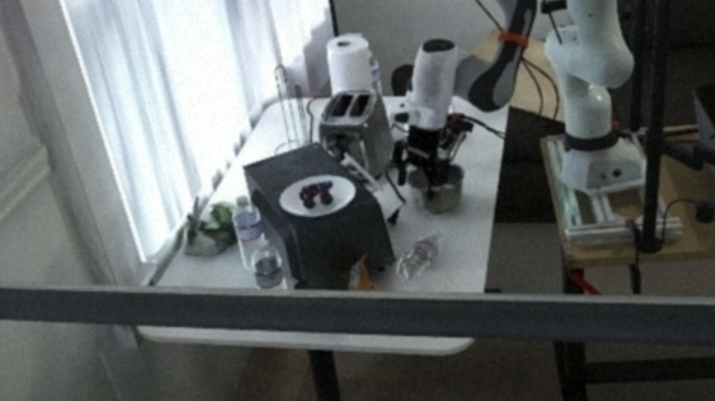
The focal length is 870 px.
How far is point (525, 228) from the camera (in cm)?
343.8
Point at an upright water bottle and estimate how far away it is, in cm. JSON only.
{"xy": [251, 220], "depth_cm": 205.3}
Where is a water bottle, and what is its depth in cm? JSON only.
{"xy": [264, 263], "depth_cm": 188.3}
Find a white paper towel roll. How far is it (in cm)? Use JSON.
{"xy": [355, 59], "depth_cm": 252.0}
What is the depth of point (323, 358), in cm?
204.0
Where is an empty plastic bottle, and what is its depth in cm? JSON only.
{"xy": [424, 247], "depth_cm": 204.7}
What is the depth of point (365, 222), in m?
1.969
